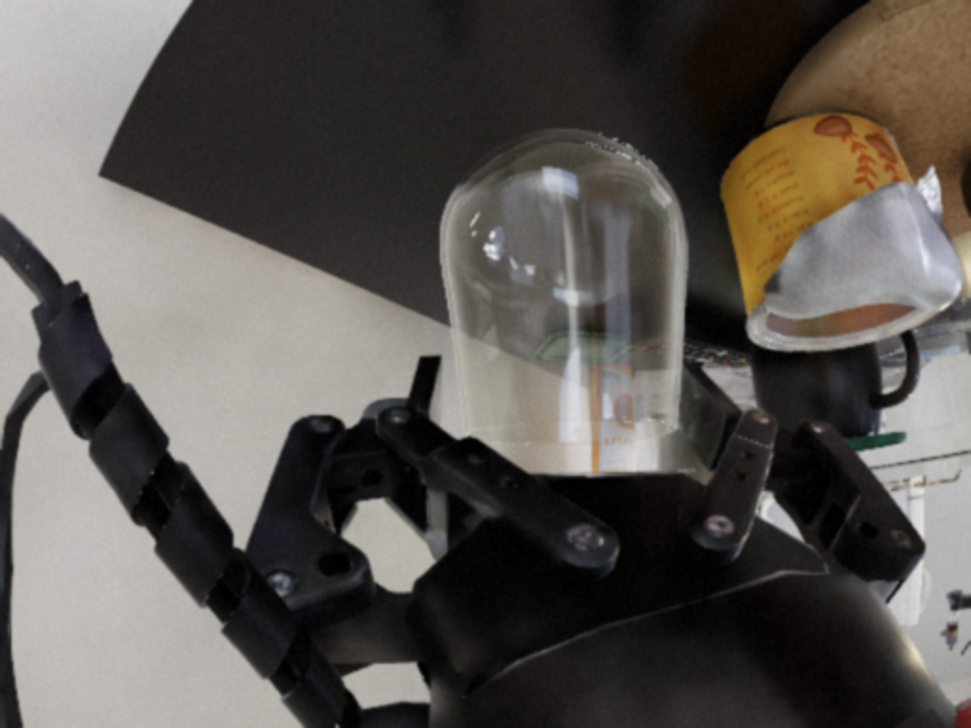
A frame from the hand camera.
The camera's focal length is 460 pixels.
1. What's the left-right separation from the fingertips to the green lid at (x=890, y=436) in cm?
22.1 to the right
2. Which one is less far from the gripper tips: pixel (x=725, y=222) or pixel (x=184, y=112)?
pixel (x=725, y=222)
3. how should u move the fingers to reach pixel (x=279, y=215) (side, height, depth)
Report lengths in cm.
12.8 to the left, 5.3 up, 6.8 forward
4. Give the vertical distance between the gripper's pointing direction and the green lid at (x=890, y=436) in the hand-mounted camera view. Report lengths in cm.
5.3 down
